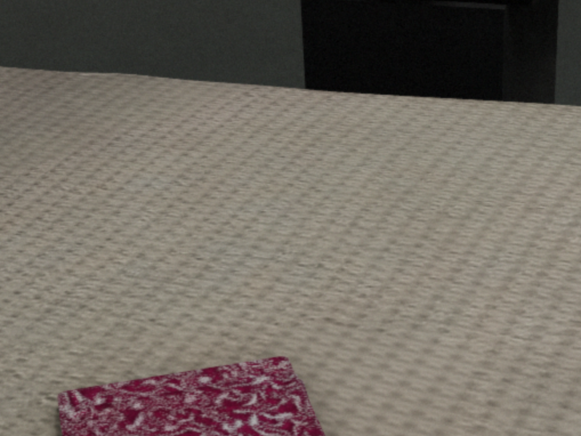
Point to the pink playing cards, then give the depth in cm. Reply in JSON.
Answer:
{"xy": [234, 427], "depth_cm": 45.4}

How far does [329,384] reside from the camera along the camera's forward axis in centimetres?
49.2

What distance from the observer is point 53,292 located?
56.5cm

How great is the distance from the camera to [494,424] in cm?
46.6

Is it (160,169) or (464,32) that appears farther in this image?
(464,32)

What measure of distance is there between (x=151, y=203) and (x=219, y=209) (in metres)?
0.04

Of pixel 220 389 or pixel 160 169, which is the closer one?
pixel 220 389

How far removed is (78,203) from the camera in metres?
0.64

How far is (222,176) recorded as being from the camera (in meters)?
0.66

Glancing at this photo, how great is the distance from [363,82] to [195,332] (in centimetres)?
43.3

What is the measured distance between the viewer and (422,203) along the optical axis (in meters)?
0.62

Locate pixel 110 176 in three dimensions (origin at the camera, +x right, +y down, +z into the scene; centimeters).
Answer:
(-9.0, -2.1, 66.9)

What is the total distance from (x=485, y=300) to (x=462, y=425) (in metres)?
0.09

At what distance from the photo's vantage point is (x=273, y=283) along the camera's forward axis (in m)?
0.56

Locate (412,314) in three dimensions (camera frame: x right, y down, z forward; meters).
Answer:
(0.048, 0.038, 0.533)

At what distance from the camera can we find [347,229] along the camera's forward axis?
1.970 feet

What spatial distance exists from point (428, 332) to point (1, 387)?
6.50 inches

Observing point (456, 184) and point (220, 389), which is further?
point (456, 184)
